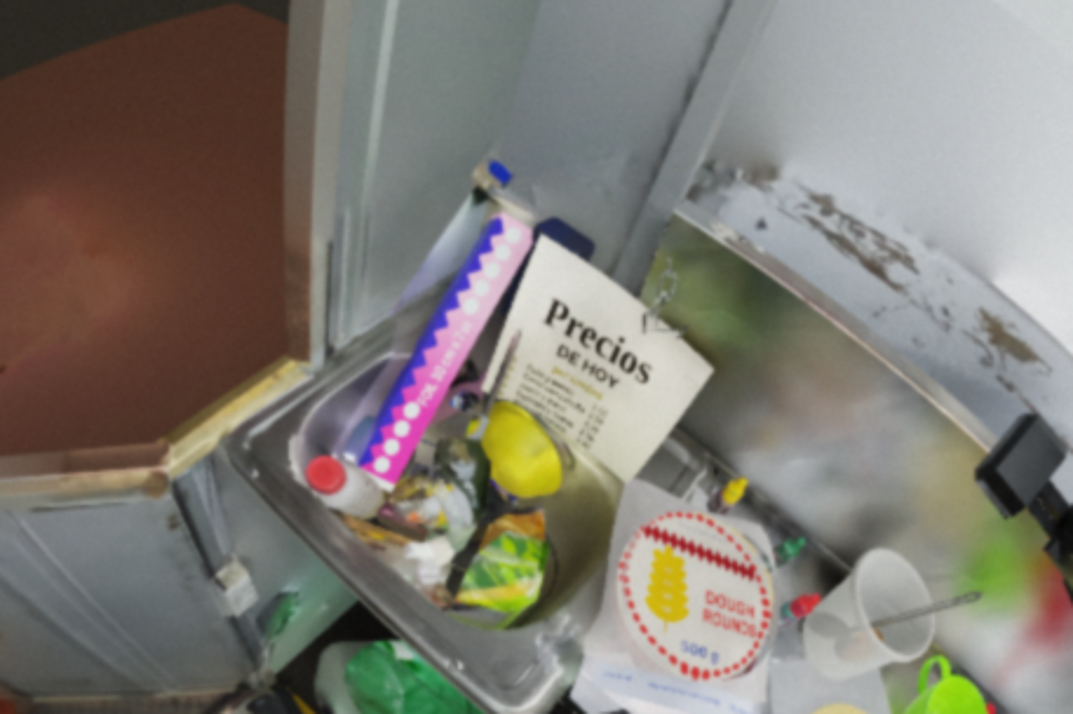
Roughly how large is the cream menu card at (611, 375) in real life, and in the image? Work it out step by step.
Real size ≈ 20.5 cm
Edge pixels: (510, 310), (678, 418)
Size in the image = √((678 - 510)² + (418 - 310)²) = 200 px
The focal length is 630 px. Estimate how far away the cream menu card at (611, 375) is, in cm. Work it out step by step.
Distance from the camera = focal length · real size / size in the image = 630 · 20.5 / 200 = 64.6 cm
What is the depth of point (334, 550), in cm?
54.2
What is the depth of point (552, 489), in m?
0.697
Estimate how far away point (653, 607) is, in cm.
49.5
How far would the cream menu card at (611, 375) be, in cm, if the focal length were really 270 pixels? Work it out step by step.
Distance from the camera = focal length · real size / size in the image = 270 · 20.5 / 200 = 27.7 cm
